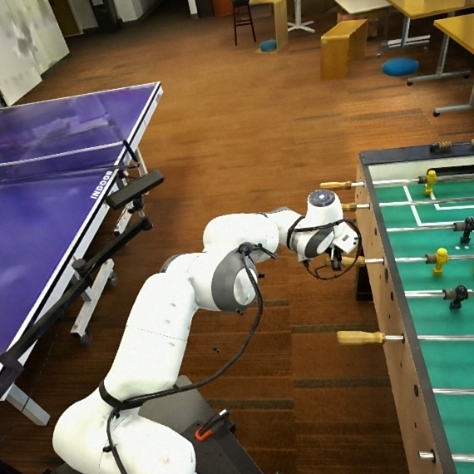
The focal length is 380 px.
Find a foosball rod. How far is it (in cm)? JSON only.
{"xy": [382, 339], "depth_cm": 101.0}
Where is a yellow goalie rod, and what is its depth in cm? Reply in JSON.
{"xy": [432, 180], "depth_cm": 147.9}
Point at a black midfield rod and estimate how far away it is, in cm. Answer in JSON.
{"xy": [460, 291], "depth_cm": 105.9}
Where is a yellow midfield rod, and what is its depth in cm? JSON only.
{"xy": [438, 256], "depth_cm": 118.0}
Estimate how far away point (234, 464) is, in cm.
93.6
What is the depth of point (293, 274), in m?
2.375
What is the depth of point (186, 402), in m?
1.074
